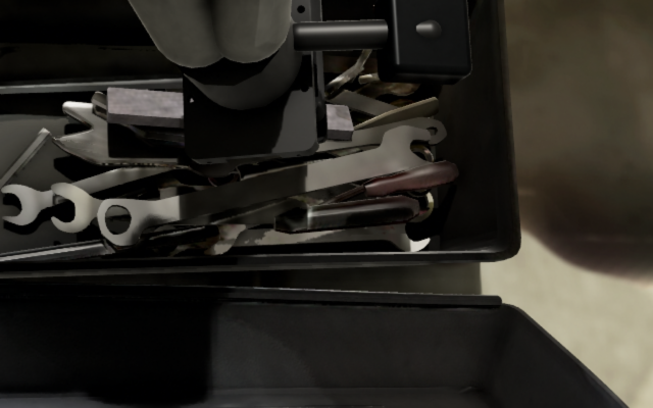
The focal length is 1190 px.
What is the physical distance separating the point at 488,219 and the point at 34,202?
26.3 centimetres

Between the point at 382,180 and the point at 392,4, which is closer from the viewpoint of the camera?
the point at 392,4

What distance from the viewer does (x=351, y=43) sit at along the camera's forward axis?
1.832 ft

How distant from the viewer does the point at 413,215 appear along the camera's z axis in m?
0.703

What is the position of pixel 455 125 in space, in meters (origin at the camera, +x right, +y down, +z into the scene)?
(0.079, -0.048, 0.725)

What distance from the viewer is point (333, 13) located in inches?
28.82

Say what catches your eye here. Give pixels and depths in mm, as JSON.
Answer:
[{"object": "grey metal bar", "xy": [131, 100], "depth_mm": 679}, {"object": "largest spanner", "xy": [383, 162], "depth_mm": 707}]

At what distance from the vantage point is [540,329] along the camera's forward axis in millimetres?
629

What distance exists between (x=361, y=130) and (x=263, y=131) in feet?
0.480

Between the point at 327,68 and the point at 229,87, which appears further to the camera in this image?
the point at 327,68

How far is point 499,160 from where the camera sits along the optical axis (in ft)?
2.189

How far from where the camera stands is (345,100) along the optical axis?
0.731 m

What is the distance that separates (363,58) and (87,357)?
0.805ft

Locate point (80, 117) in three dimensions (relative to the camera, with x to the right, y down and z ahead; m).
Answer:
(-0.144, -0.050, 0.693)

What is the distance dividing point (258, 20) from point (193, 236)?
8.02 inches

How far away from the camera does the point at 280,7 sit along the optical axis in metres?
0.512

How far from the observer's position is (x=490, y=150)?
678 mm

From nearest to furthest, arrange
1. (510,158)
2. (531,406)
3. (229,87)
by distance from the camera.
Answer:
1. (229,87)
2. (531,406)
3. (510,158)
